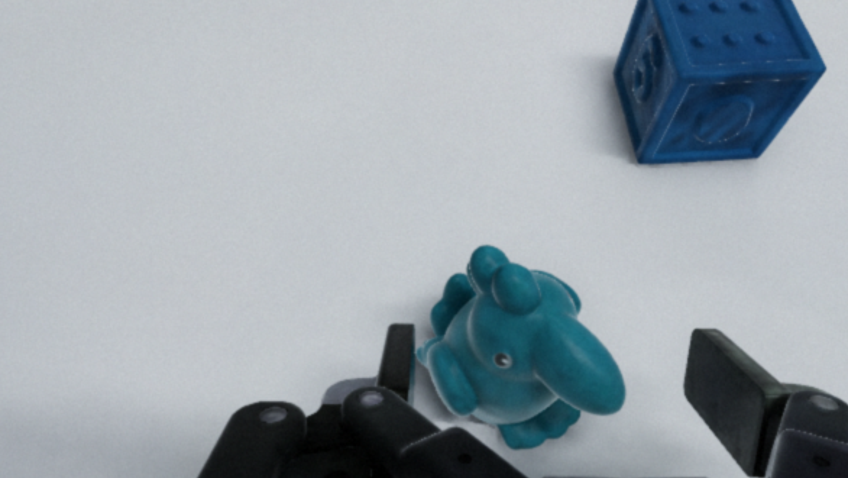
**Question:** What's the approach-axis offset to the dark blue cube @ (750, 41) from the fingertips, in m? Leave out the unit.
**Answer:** 0.072

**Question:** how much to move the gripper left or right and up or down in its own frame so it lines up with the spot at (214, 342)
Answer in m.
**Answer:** 0.114 left, then 0.020 down

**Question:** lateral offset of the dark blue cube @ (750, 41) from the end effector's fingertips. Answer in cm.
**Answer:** 8.6 right

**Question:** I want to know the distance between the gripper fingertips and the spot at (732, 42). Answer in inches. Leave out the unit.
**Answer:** 5.3

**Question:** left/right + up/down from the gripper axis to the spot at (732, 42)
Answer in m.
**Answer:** 0.078 right, then 0.086 up

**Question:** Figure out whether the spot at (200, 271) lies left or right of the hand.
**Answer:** left

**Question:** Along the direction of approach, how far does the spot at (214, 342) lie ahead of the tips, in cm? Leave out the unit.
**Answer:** 4.2

